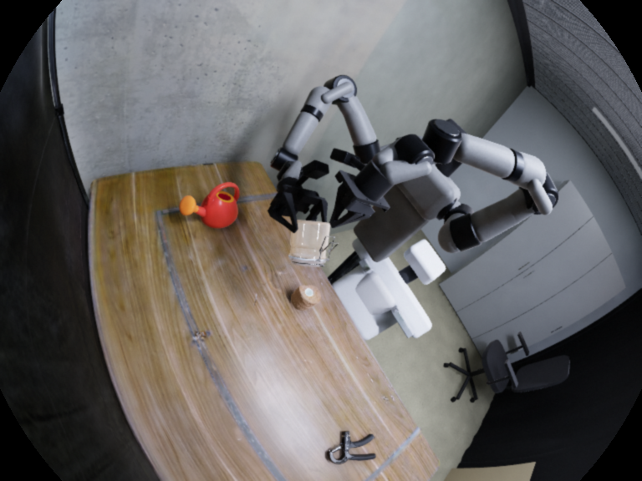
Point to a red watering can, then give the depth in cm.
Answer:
[219,215], 70.5 cm

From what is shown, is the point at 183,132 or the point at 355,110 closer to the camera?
the point at 355,110

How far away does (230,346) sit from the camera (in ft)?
1.842

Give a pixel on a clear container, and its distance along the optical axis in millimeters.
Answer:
(315, 244), 470 millimeters

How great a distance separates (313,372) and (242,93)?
0.926 m

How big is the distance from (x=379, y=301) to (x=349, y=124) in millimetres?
712

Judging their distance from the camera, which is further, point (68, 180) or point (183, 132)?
point (183, 132)

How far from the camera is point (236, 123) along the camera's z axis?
810 millimetres

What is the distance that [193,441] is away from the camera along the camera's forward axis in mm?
371

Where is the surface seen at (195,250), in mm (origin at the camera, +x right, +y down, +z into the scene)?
(-379, 29, 668)

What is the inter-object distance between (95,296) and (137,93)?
0.593 metres

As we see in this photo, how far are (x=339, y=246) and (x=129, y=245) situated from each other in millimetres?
1837

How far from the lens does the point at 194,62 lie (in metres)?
0.522

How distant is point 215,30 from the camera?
1.537ft

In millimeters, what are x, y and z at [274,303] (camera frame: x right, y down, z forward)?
(-137, 186, 695)

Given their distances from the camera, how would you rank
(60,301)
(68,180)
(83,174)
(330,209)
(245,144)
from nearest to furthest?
(60,301)
(68,180)
(83,174)
(245,144)
(330,209)

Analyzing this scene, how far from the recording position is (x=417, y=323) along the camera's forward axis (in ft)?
3.056

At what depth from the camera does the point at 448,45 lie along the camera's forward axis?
880 millimetres

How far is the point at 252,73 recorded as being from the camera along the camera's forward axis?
666 mm

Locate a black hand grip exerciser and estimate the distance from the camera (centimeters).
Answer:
[346, 448], 48.9 centimeters
